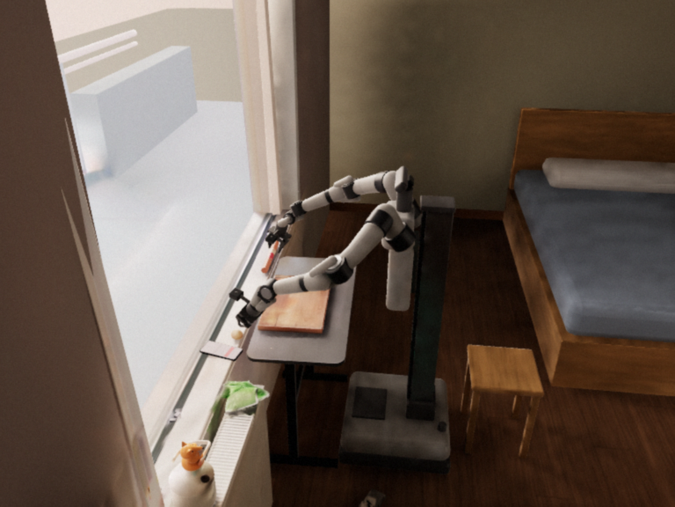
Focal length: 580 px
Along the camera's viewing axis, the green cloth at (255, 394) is 1.99 m out.
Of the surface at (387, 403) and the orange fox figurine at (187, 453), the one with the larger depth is the surface at (387, 403).
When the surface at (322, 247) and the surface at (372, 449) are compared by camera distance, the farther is the surface at (322, 247).
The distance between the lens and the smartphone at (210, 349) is 2.24 m.
